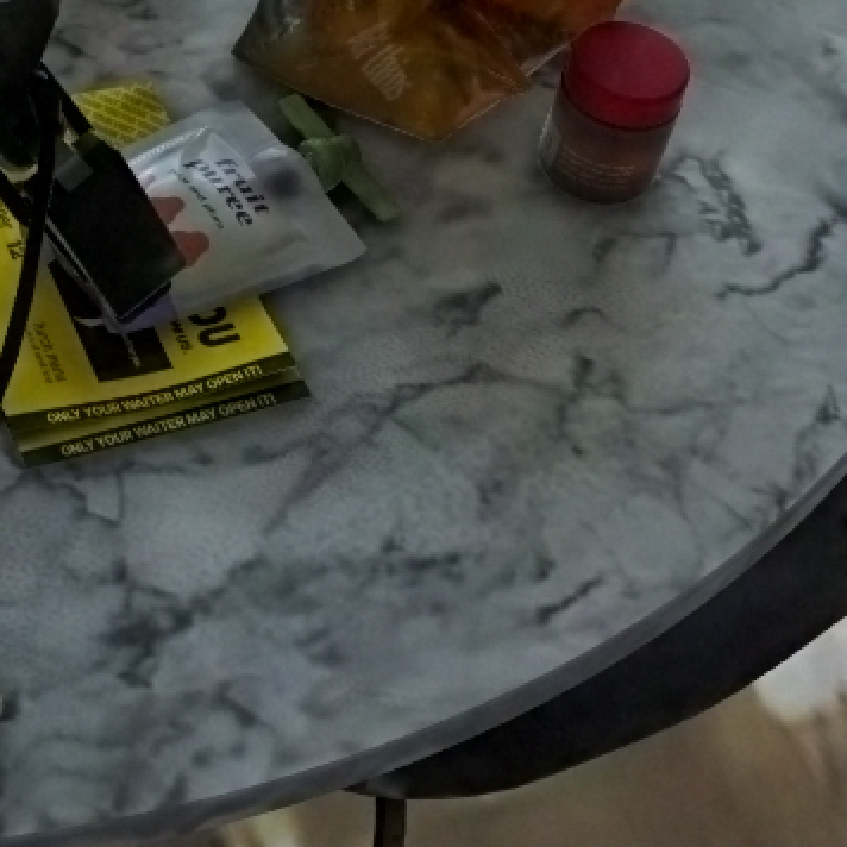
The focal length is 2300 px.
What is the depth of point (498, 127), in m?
0.883
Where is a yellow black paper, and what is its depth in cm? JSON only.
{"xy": [201, 410], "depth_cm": 77.5}
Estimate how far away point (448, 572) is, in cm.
74.6
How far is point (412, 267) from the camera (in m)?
0.830
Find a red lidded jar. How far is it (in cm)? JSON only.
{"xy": [579, 165], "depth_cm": 84.8}
